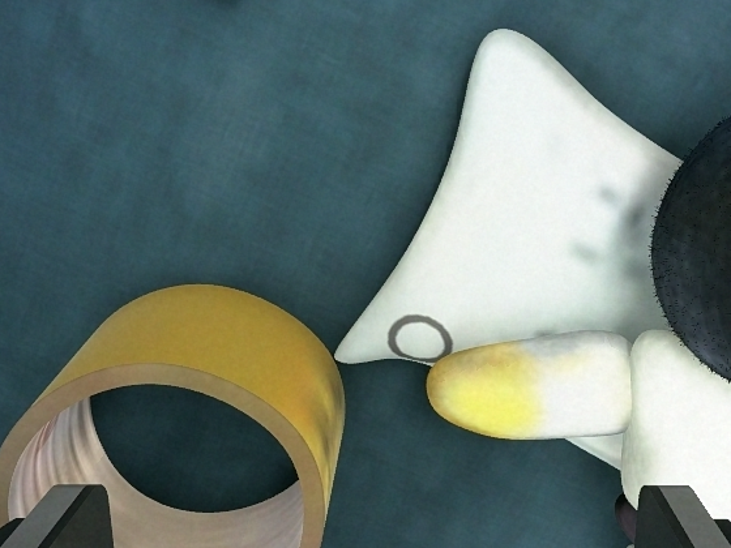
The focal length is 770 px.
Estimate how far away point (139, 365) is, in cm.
18.9
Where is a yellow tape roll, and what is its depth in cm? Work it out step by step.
Location: (268, 355)
Endpoints: (23, 416), (344, 416)
Apparent span = 344 − 23 = 321 px
Actual span ≈ 8.6 cm
Distance = focal length × actual span / apparent span = 770 × 8.6 / 321 = 20.6 cm
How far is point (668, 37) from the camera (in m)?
0.224
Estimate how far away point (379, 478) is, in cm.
26.3
